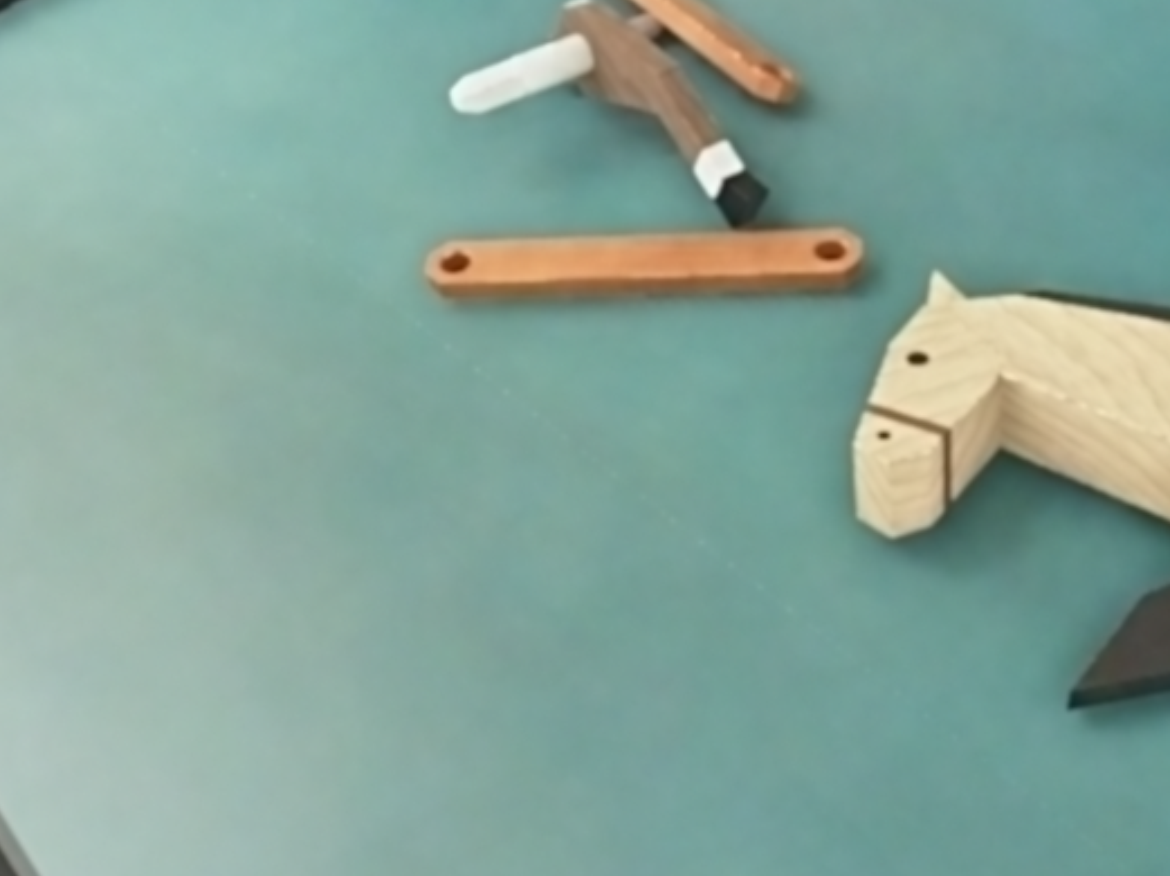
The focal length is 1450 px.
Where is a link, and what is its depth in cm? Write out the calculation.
Position in the image: (654, 254)
Opposite edges: (427, 272), (861, 257)
Span in the image = √((861 - 427)² + (272 - 257)²) = 434 px
True span ≈ 10.4 cm
Depth = focal length · true span / span in the image = 1450 · 10.4 / 434 = 34.7 cm
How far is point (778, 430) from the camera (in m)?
0.310
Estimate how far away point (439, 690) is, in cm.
27.3
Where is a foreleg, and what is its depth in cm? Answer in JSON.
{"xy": [654, 77], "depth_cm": 35.8}
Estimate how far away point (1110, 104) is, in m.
0.379
